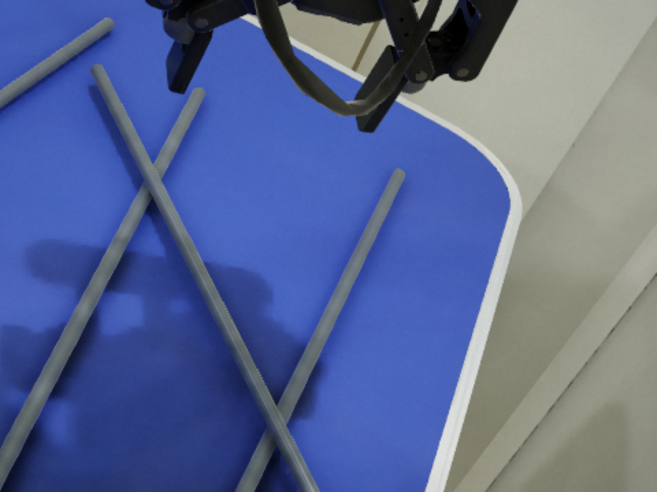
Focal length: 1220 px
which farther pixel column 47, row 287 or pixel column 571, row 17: pixel column 571, row 17
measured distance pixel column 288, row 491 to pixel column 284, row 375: 7.7 centimetres
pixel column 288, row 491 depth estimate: 59.9 centimetres
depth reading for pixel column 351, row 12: 50.0 centimetres
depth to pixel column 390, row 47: 54.6 centimetres
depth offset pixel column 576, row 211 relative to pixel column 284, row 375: 48.7 centimetres
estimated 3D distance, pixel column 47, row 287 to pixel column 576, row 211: 63.8 centimetres
